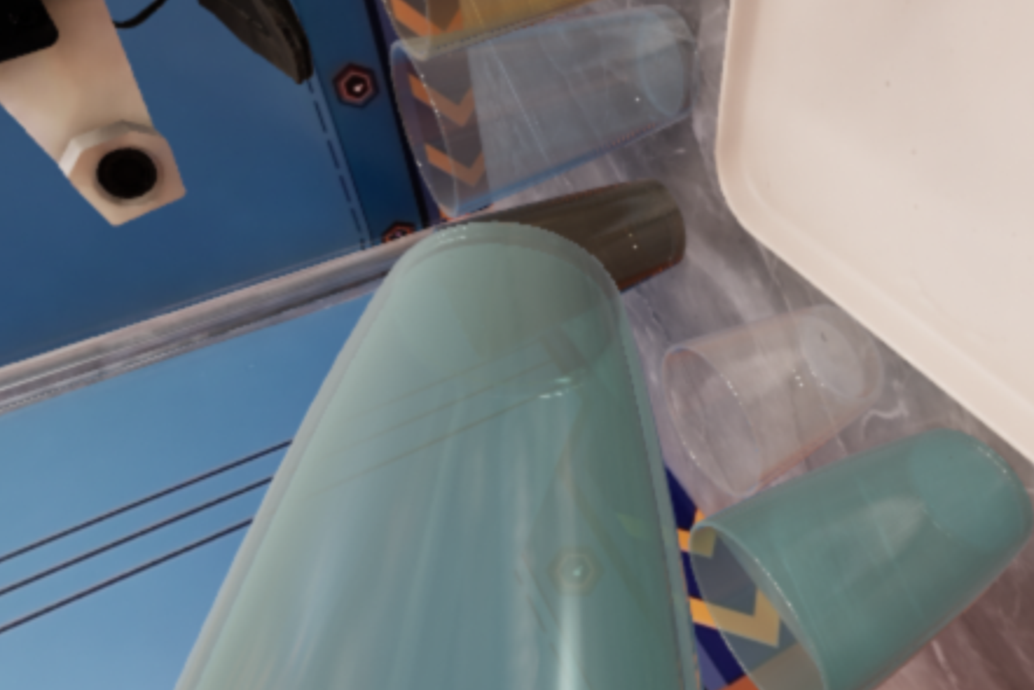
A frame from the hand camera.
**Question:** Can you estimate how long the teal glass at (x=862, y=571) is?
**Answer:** 13.1 cm.

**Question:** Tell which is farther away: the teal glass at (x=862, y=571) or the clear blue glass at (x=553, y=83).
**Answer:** The clear blue glass.

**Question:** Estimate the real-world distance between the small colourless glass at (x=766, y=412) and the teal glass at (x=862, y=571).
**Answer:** 6.9 cm.

